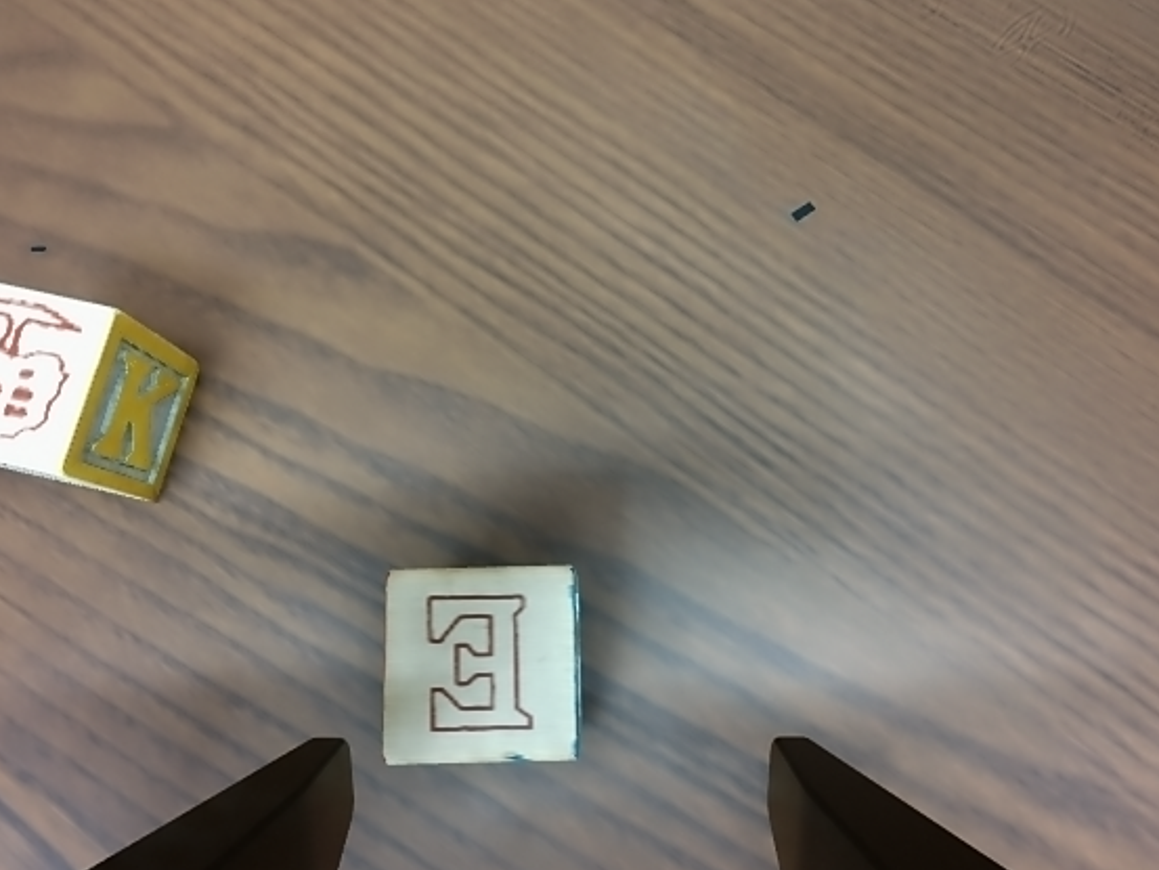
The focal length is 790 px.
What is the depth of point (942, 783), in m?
0.15
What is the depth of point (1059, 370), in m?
0.16
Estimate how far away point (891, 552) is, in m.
0.16
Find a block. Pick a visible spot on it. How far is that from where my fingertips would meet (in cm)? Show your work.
Where the fingertips would meet: at (560, 778), depth ~ 9.6 cm
Block: at (520, 634), depth ~ 12.4 cm
Forward = object depth - fingertip depth = 12.4 - 9.6 = 2.8 cm
Right of the fingertips ~ -0.7 cm
Down from the fingertips ~ -1.2 cm
Straight-line distance = sqrt(forward**2 + right**2 + down**2) = sqrt(2.8**2 + (-0.7)**2 + (-1.2)**2) = 3.1 cm
